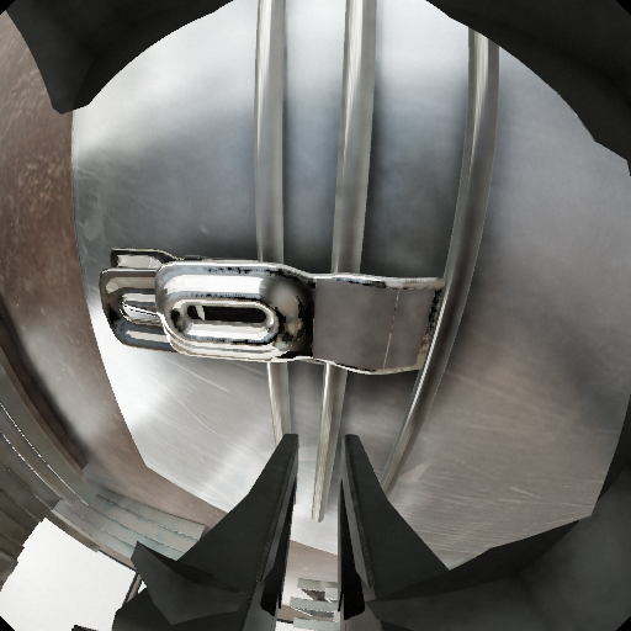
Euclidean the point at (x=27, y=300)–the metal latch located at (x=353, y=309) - 0.30 m
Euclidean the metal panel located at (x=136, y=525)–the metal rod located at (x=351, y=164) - 0.61 m
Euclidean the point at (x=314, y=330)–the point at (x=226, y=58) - 0.08 m
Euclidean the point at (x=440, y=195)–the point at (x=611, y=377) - 0.09 m
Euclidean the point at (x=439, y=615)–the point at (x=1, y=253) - 0.35 m
